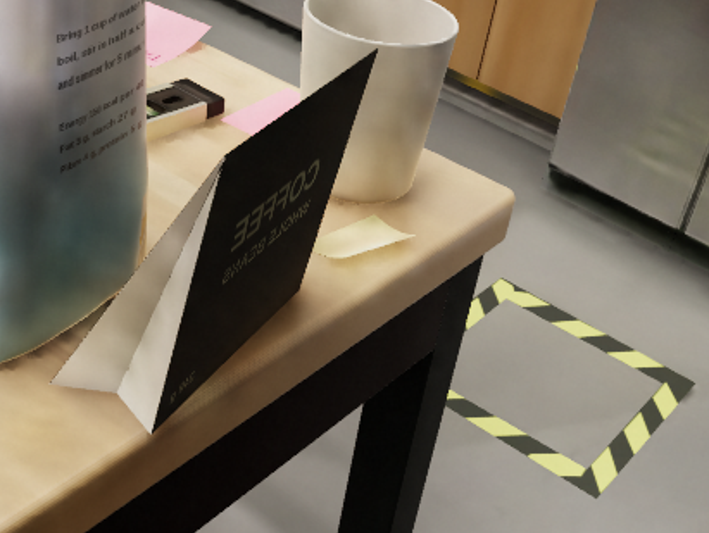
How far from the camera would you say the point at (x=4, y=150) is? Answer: It's 47.6 cm away.
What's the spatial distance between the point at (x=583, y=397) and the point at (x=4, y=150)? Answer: Best guess: 188.8 cm.
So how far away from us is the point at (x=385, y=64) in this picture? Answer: That's 64.7 cm.
